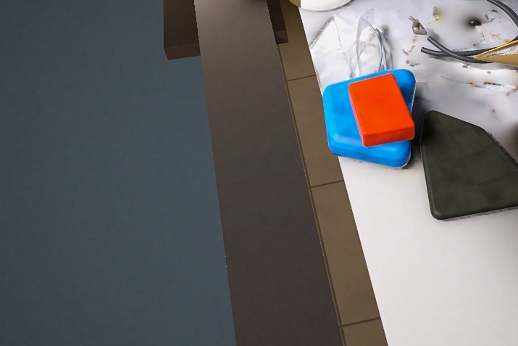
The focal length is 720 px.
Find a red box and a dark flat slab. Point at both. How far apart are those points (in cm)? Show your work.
Red box: at (370, 112), depth ≈ 94.1 cm
Dark flat slab: at (459, 147), depth ≈ 96.0 cm
Difference across the image ≈ 12.8 cm
Depth difference = 96.0 - 94.1 = 1.9 cm
Straight-line distance = √(difference across the image² + depth difference²) = √(12.8² + 1.9²) = 12.9 cm
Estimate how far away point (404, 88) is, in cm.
100.0
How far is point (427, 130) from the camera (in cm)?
98.3
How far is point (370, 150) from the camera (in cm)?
94.7
